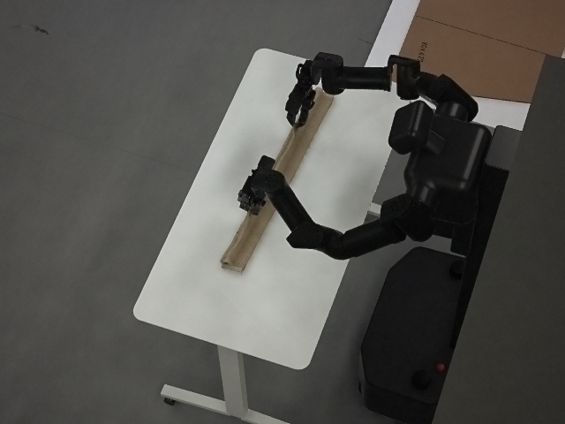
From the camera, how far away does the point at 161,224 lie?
212.41 inches

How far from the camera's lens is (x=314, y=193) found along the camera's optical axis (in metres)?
4.502

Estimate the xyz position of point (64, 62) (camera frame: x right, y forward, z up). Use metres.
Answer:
(-0.974, 5.884, 0.670)

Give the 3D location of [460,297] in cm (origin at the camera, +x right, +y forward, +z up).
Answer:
(59.2, 437.0, -28.3)

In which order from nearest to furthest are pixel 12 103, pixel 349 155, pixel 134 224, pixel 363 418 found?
pixel 349 155
pixel 363 418
pixel 134 224
pixel 12 103

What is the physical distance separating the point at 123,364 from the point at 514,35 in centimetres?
222.0

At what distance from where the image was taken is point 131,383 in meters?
5.010

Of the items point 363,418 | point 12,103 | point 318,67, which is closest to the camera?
point 318,67

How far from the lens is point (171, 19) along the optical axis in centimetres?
599.6

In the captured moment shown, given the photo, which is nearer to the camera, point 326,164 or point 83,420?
point 326,164

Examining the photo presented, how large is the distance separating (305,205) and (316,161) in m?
0.187

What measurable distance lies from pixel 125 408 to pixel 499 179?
1.898m

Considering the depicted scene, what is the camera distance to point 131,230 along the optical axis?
5.385 meters

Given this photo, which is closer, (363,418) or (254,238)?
(254,238)

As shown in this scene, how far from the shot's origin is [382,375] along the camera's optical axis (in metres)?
4.627

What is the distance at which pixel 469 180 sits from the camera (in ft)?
12.404

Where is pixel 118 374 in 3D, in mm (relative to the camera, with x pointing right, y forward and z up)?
(-627, 5034, -621)

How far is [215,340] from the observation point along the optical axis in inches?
165.42

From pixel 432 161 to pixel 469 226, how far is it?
271 millimetres

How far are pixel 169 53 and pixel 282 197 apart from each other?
201.2 cm

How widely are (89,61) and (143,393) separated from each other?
65.52 inches

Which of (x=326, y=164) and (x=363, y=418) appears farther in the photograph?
(x=363, y=418)

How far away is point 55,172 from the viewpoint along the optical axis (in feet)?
18.235
